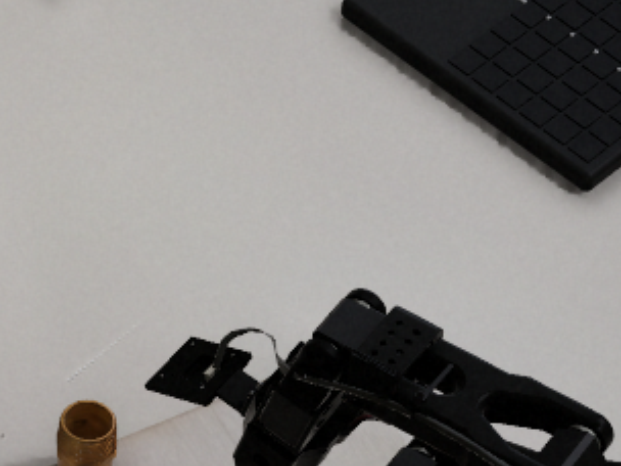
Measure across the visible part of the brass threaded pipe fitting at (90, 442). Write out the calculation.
Real size: about 3.2 cm
Edge pixels: (57, 442), (115, 442)
Size in the image = 115 - 57 = 58 px
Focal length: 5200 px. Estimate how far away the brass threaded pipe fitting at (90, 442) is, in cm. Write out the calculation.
Depth = focal length * real size / size in the image = 5200 * 3.2 / 58 = 286.9 cm
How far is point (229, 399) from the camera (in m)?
2.75
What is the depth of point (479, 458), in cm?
262.7
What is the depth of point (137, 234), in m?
3.02
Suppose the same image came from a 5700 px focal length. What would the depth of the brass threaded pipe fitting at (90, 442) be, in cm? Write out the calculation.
Depth = focal length * real size / size in the image = 5700 * 3.2 / 58 = 314.5 cm
